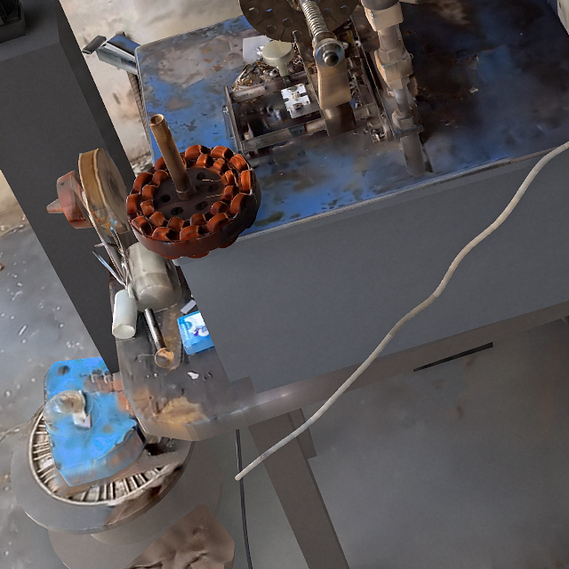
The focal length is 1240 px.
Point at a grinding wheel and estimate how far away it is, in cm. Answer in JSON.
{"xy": [112, 209], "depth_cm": 149.1}
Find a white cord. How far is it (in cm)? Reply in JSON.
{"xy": [544, 160], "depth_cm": 117.3}
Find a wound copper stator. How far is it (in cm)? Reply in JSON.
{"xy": [192, 183], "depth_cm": 119.2}
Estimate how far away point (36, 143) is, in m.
1.60
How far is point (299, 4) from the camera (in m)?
1.17
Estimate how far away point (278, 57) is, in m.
1.27
